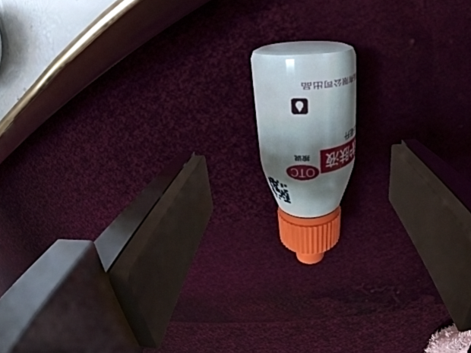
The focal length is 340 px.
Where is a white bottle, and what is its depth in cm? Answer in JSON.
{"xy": [287, 89], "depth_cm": 7.7}
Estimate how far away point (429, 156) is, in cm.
6.7
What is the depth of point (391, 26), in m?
0.094
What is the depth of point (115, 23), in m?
0.070
